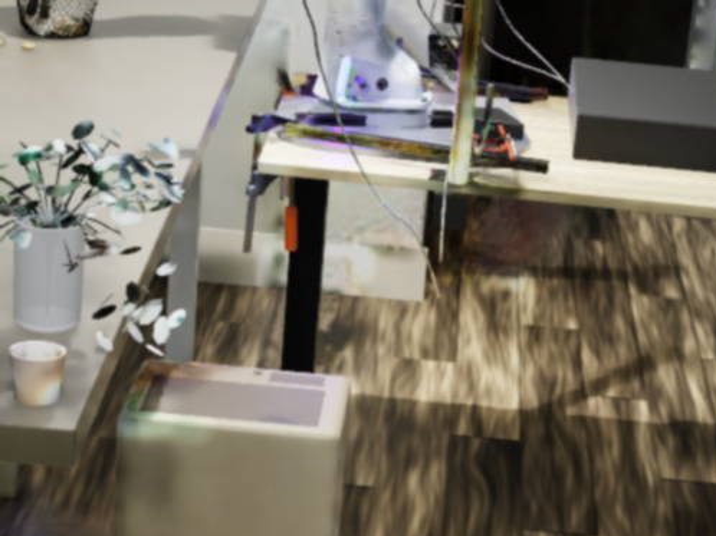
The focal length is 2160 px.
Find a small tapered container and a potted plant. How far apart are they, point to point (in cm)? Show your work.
Small tapered container: at (38, 387), depth: about 234.7 cm
Potted plant: at (55, 191), depth: about 248.3 cm
Offset across the image: about 21.9 cm
Depth offset = 248.3 - 234.7 = 13.6 cm
Distance = sqrt(offset across the image^2 + depth offset^2) = sqrt(21.9^2 + 13.6^2) = 25.8 cm
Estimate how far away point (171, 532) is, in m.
3.21
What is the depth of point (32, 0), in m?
3.99
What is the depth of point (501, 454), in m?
4.67
